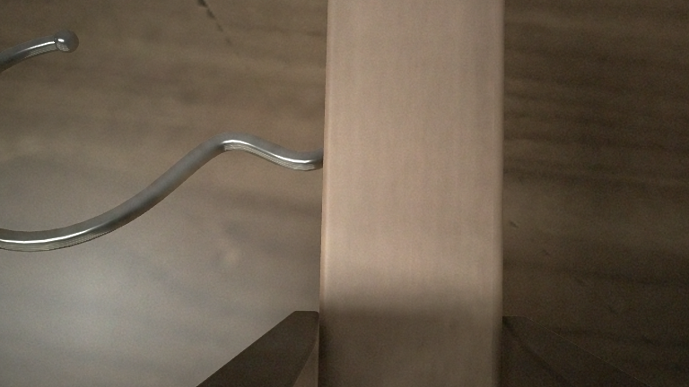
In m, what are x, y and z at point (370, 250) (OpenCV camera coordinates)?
(0.004, 0.009, 0.106)

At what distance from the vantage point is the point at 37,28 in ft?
0.635

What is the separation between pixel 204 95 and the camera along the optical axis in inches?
7.56

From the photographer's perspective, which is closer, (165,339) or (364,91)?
(364,91)

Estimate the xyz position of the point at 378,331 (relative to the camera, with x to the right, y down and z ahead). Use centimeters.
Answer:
(0.5, 2.1, 10.5)

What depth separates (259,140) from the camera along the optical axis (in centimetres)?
11.5

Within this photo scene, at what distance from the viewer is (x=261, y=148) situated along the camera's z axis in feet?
0.373

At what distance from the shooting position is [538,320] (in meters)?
0.187

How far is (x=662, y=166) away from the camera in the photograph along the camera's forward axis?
0.622ft

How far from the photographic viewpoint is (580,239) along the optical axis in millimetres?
189

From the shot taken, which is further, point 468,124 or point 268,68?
point 268,68

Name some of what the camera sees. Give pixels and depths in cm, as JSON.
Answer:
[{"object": "light wooden bar", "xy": [414, 129], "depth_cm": 10.7}]

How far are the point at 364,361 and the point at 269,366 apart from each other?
2.4 centimetres

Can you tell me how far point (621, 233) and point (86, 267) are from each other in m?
0.144

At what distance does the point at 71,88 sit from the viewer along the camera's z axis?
0.192 metres

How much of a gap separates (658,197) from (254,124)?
0.111 metres
